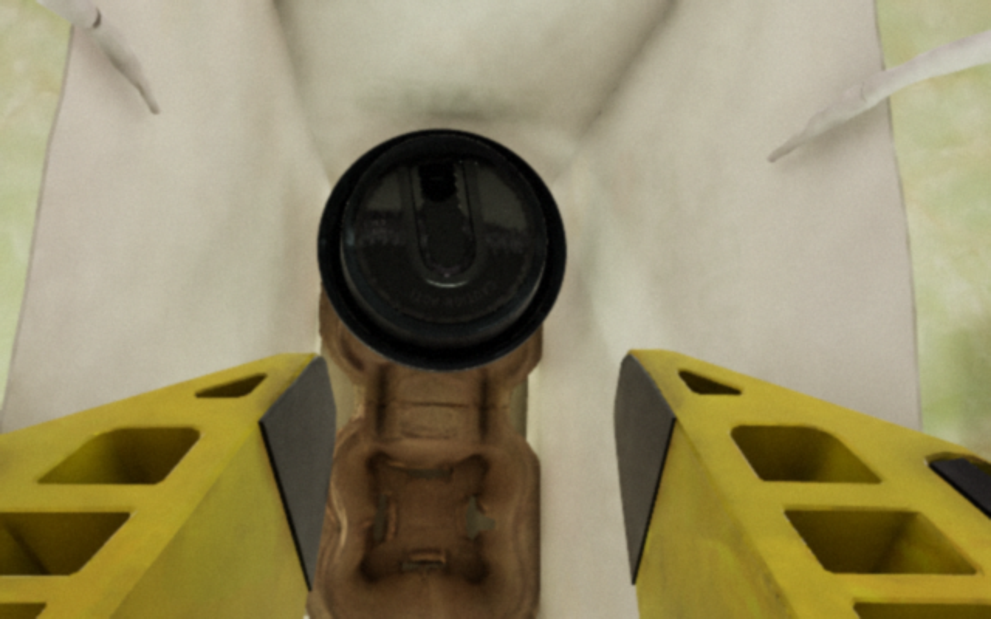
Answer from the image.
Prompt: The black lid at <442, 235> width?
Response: 89 millimetres.

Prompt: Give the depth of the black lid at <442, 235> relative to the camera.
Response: 232 millimetres.

